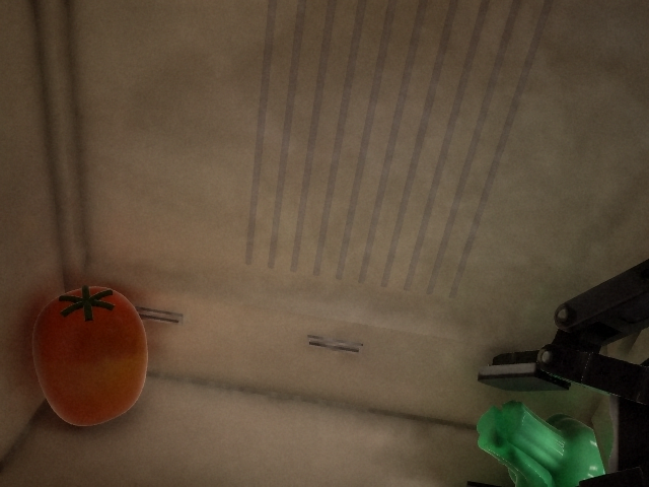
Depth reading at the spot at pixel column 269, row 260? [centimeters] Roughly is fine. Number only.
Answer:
27
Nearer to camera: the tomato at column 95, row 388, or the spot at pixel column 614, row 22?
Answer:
spot at pixel column 614, row 22
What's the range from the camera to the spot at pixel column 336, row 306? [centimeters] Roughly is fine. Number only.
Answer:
28
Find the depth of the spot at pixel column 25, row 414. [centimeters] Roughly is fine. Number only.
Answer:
26
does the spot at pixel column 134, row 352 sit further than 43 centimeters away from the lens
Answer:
No.
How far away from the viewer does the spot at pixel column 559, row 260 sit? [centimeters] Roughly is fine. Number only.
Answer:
26
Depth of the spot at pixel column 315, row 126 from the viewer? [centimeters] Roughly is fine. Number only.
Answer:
23
